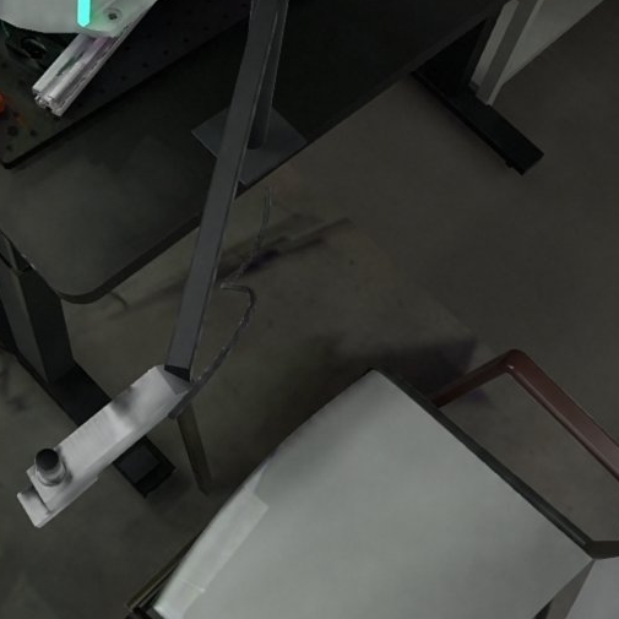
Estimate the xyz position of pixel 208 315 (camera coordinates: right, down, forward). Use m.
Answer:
(-0.181, 0.011, 1.754)

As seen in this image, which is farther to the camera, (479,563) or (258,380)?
(258,380)

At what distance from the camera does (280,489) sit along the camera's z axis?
1226 mm

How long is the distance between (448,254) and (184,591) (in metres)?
0.940

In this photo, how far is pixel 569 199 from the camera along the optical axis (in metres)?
1.969

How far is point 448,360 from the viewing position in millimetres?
1781

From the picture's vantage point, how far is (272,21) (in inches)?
27.96

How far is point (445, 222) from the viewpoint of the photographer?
1904mm

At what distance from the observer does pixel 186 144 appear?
0.904m

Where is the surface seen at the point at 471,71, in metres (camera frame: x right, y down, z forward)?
(0.321, -0.472, 1.884)

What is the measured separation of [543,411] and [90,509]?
32.01 inches

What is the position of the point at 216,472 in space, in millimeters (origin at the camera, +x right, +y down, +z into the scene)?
(-155, 272, 1639)

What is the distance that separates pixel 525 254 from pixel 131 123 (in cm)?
116.0

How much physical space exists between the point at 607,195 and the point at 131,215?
4.516ft

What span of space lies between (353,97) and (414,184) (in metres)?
0.994

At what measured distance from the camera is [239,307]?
1769 mm

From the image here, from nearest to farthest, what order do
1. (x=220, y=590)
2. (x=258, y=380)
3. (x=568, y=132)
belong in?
(x=220, y=590) → (x=258, y=380) → (x=568, y=132)

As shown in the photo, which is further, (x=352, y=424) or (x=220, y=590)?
(x=352, y=424)

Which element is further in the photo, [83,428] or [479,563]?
[479,563]

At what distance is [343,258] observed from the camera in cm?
184.0

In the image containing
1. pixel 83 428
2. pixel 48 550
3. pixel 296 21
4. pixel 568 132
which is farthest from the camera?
pixel 568 132

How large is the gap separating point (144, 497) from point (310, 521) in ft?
1.403

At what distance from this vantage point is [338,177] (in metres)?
1.914
